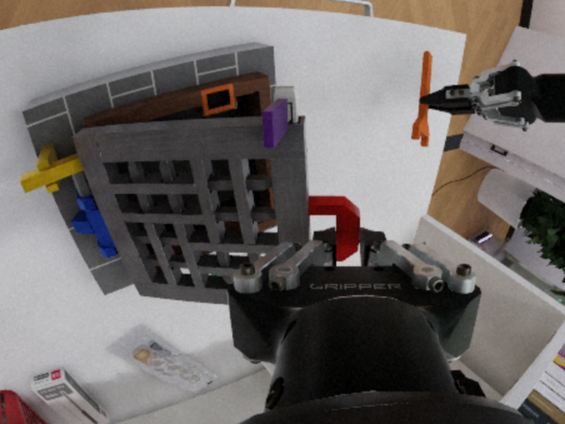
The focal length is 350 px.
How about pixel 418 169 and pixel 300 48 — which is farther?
pixel 418 169

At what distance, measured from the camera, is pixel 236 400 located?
1.800ft

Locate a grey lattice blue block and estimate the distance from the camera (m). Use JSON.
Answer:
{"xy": [116, 224], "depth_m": 0.238}

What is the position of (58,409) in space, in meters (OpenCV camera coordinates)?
(-0.327, 0.286, 0.375)

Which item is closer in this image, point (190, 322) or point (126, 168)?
point (126, 168)

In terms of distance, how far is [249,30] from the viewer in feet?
0.977

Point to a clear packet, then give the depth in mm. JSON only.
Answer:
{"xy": [141, 347], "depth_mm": 414}

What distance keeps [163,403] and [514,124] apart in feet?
2.138

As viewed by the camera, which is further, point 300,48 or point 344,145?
point 344,145

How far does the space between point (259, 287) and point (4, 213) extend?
294 mm

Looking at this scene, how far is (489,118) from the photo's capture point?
30.5 centimetres

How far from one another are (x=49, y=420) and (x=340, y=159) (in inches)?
24.07

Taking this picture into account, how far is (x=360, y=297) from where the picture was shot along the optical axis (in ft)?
0.296

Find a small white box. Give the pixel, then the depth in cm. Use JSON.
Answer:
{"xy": [48, 383], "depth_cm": 34.9}

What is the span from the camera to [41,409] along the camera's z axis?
388 mm

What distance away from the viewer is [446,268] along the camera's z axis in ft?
0.386

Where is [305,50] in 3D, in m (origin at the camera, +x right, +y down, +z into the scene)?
(0.022, -0.168, 0.337)

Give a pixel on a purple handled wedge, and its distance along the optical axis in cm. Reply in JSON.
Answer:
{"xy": [270, 126], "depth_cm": 15.0}

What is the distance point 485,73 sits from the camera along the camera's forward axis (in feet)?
0.897

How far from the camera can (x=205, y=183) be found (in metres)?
0.206

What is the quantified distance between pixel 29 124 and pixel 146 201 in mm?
115
